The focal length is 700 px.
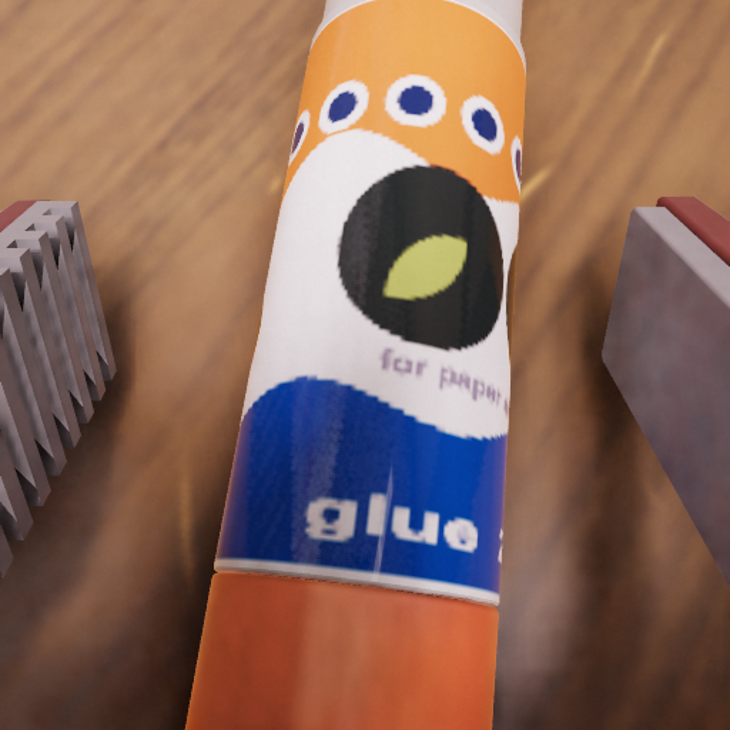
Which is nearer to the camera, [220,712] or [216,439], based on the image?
[220,712]

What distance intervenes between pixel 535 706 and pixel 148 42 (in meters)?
0.105

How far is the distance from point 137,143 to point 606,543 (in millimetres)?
83

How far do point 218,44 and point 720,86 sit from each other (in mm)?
76

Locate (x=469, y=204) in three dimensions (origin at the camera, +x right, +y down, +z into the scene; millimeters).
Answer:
(10, -15, 68)

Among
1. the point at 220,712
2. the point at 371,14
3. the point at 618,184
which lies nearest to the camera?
the point at 220,712

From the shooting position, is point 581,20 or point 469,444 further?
point 581,20

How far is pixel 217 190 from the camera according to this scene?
9.8 cm

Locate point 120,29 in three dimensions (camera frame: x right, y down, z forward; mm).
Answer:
(-38, -52, 108)

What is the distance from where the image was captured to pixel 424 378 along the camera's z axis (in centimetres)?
6.0

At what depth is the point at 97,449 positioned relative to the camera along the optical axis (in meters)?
0.085

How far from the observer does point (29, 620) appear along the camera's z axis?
79mm

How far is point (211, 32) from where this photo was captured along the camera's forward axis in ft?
0.353

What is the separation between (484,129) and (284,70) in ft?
0.152

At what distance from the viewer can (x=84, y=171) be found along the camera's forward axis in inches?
3.90

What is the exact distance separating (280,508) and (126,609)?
0.109 ft

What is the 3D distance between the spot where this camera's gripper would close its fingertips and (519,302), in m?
0.027

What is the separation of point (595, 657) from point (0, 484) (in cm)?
6.3

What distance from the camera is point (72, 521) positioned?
8.2cm

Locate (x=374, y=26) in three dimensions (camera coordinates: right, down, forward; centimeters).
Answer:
(0.1, -3.6, 7.4)

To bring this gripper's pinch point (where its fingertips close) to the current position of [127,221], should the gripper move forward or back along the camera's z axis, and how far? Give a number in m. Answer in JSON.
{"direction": "forward", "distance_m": 0.021}

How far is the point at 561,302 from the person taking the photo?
0.092 meters

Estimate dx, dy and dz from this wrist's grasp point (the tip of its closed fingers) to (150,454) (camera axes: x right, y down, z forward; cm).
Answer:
(-2.5, 1.9, 1.0)

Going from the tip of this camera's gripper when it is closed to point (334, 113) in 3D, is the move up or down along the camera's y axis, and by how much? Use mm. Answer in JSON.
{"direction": "up", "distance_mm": 17}

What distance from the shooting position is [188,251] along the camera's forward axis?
0.095m

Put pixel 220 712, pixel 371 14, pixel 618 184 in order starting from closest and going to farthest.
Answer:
pixel 220 712 < pixel 371 14 < pixel 618 184

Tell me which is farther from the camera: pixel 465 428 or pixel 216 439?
pixel 216 439
